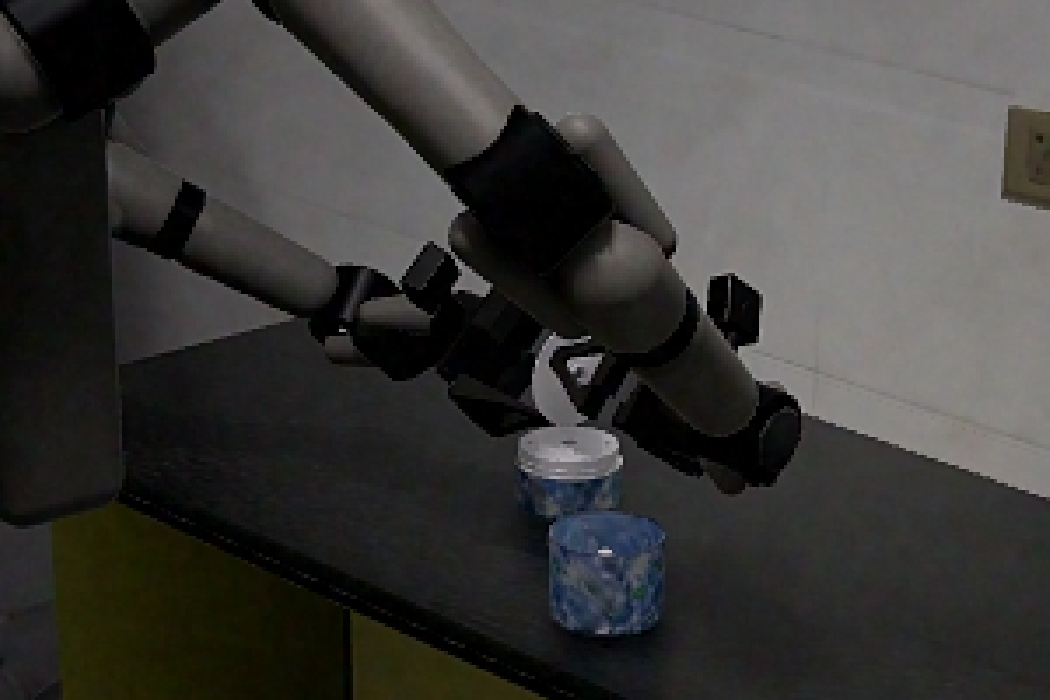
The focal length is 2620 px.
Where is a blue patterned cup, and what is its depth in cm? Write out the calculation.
Position in the image: (617, 582)
Edges: (549, 574), (665, 574)
Size in the image = 665 − 549 = 116 px
Physical size ≈ 8.6 cm
Depth = focal length × physical size ÷ size in the image = 2620 × 8.6 ÷ 116 = 194.2 cm
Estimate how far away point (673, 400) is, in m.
1.698
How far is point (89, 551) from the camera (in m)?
2.341
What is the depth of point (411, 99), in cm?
154.1
